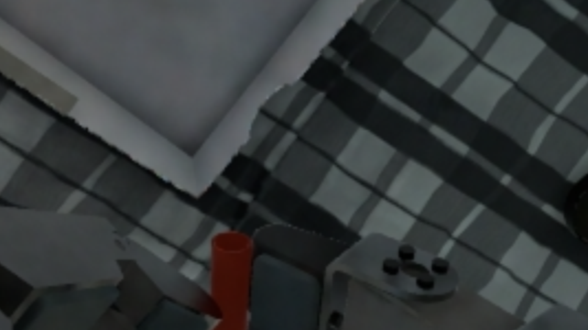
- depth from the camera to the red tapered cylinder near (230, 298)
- 179 mm.
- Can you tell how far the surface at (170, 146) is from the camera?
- 229 mm.
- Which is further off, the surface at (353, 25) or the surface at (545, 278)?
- The surface at (545, 278).
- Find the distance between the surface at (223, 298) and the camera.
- 179 mm.
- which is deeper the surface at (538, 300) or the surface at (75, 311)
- The surface at (538, 300).
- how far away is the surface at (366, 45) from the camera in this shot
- 237 mm.
